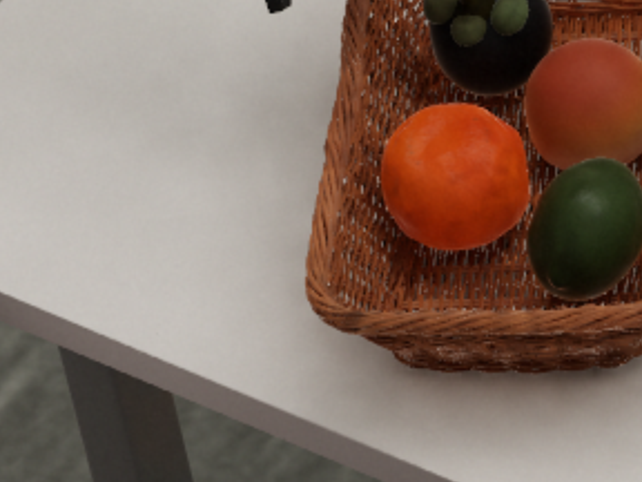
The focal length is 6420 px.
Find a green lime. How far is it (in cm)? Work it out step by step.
Position in the image: (585, 230)
Endpoints: (555, 294), (620, 163)
Size in pixels = √((620 - 555)² + (294 - 163)²) = 146 px
True size ≈ 7.2 cm
Distance from the camera = focal length · true size / size in pixels = 6420 · 7.2 / 146 = 316.6 cm
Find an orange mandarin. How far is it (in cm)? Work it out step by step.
Position in the image: (440, 188)
Endpoints: (381, 182), (527, 171)
Size in pixels = √((527 - 381)² + (182 - 171)²) = 146 px
True size ≈ 7.3 cm
Distance from the camera = focal length · true size / size in pixels = 6420 · 7.3 / 146 = 321.0 cm
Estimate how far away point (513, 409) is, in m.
3.146
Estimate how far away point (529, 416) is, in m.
3.142
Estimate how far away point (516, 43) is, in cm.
322.2
